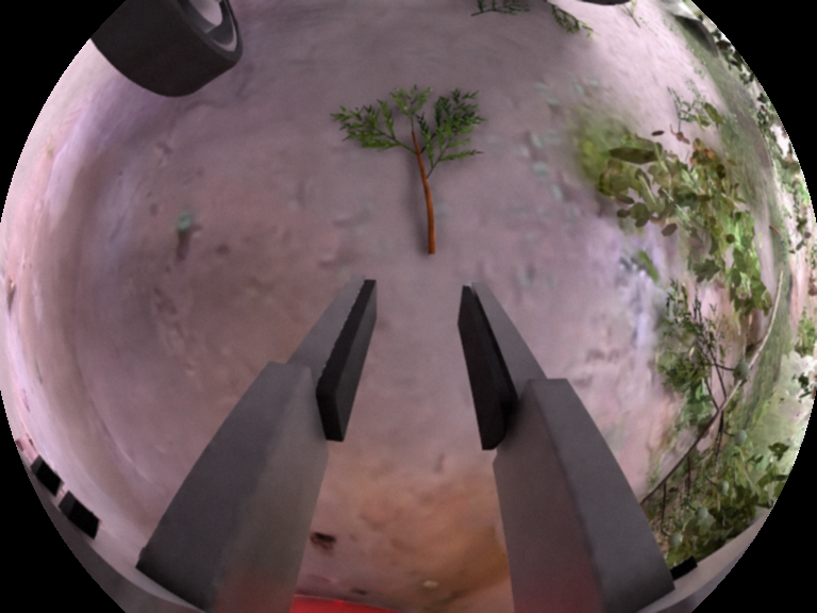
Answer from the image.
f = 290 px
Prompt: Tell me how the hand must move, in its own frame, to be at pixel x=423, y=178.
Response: 0.1 inches right; 1.3 inches up; 3.6 inches forward

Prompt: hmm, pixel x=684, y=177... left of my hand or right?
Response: Right

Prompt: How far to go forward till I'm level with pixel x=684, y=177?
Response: 4.0 inches

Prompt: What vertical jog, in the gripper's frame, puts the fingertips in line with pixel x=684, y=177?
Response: 2.6 inches up

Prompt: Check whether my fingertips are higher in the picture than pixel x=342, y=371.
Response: Yes

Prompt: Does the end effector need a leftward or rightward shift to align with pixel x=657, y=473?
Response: Right

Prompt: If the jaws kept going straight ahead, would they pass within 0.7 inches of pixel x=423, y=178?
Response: No

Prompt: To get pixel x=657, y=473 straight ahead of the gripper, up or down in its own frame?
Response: Down

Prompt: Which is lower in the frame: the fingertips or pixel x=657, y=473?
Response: Pixel x=657, y=473

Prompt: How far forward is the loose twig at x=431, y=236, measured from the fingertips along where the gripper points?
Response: 3.1 inches

